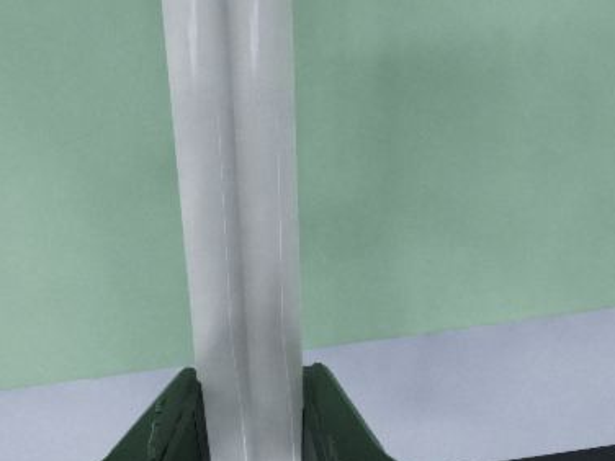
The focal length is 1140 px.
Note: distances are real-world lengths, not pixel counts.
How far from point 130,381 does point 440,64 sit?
114mm

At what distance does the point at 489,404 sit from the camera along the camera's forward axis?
0.236 m

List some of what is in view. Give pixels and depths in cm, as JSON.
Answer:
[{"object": "white chopstick", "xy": [197, 90], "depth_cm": 10.4}]

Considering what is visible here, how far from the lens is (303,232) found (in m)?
0.171

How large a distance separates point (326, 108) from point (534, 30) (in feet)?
0.094

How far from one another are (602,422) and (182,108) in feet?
0.532

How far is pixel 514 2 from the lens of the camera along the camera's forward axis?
0.136 meters

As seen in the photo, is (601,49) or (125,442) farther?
(601,49)

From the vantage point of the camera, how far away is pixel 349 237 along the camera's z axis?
0.172 m

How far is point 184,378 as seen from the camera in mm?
138

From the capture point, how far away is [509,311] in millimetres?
186

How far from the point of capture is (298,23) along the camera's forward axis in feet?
0.457

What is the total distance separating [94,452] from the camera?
25.4cm

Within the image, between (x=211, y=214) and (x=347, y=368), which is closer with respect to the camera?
(x=211, y=214)

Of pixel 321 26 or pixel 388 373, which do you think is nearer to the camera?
pixel 321 26

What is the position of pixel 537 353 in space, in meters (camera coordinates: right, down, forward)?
(0.044, 0.024, 0.220)

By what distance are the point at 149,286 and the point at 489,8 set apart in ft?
0.244

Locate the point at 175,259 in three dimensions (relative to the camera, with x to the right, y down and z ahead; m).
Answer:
(-0.020, 0.004, 0.176)
